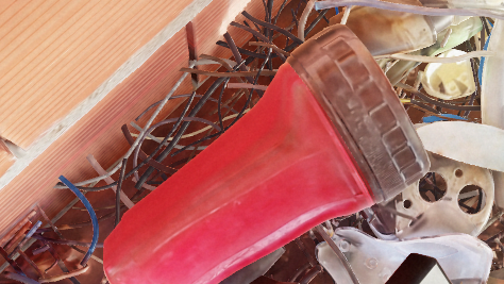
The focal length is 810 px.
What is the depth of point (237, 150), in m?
0.51
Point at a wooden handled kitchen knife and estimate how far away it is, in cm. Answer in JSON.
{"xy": [467, 145], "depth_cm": 59.9}
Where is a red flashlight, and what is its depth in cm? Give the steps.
Pixel: (323, 132)
Opposite edges: (104, 272), (394, 90)
Apparent size = √((394 - 104)² + (272 - 90)²) = 342 px
Actual size ≈ 21.0 cm
Depth = focal length · actual size / apparent size = 810 · 21.0 / 342 = 49.7 cm
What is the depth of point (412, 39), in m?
0.59
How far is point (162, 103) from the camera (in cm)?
60.9
